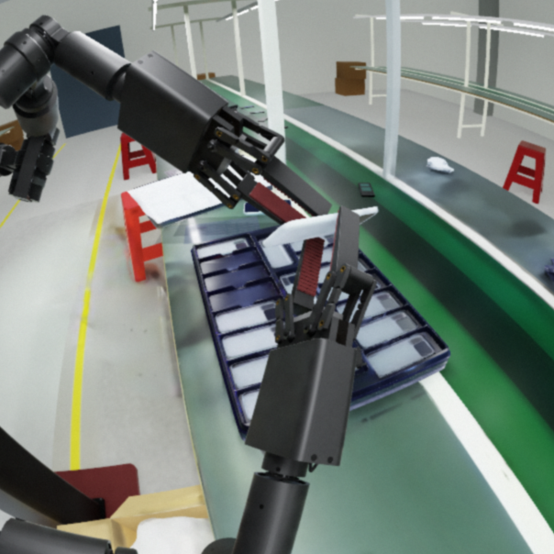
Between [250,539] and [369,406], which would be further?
[369,406]

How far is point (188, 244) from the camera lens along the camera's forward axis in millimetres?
998

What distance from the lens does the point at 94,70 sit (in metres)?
0.268

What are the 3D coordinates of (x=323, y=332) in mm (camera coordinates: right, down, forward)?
(37, 44, 274)

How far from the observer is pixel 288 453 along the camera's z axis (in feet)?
0.745

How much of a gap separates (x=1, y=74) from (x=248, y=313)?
1.957 ft

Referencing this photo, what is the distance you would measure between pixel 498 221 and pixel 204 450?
110.1cm

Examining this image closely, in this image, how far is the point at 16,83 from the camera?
0.248 m

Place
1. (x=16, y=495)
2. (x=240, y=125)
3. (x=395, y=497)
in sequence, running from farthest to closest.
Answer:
(x=16, y=495), (x=395, y=497), (x=240, y=125)

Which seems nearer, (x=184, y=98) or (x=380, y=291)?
(x=184, y=98)

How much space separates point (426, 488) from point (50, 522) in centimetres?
98.2

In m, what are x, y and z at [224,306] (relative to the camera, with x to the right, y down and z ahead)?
(-0.111, 0.064, 0.733)

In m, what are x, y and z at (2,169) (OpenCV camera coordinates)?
(-0.544, -0.205, 0.518)

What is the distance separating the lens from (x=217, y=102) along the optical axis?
0.927ft

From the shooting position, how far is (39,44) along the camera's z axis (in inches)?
9.64

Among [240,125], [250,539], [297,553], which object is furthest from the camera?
[297,553]

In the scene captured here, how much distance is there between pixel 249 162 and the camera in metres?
0.300

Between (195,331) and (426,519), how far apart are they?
56.5 centimetres

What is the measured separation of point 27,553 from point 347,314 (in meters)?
0.348

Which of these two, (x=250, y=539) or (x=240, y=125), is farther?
(x=240, y=125)

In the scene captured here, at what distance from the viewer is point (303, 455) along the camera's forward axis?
0.221m

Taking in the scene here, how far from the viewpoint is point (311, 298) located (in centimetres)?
35.8

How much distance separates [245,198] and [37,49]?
0.281 meters
